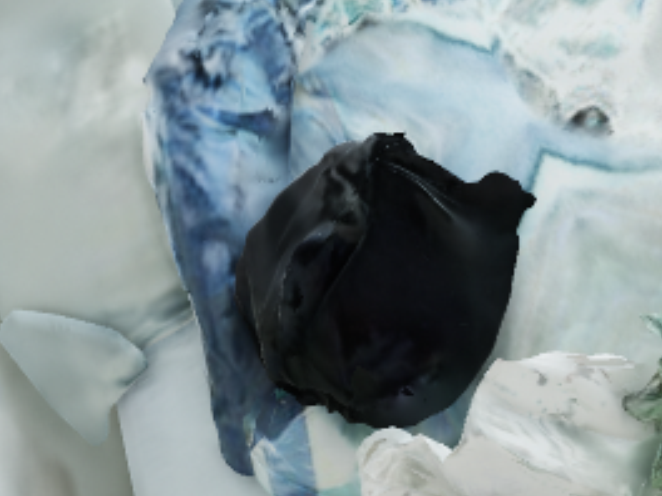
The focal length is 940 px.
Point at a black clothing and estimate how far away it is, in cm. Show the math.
Location: (347, 251)
Opposite edges: (325, 405), (423, 155)
Span in the image = √((423 - 325)² + (405 - 155)²) = 269 px
Real span ≈ 29.0 cm
Depth = focal length × real span / span in the image = 940 × 29.0 / 269 = 101.3 cm
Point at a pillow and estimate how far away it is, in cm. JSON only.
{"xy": [111, 13], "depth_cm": 135.5}
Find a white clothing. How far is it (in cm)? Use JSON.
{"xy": [527, 449], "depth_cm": 82.3}
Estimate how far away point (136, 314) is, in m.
1.153
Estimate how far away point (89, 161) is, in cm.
121.4
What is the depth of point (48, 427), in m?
1.215
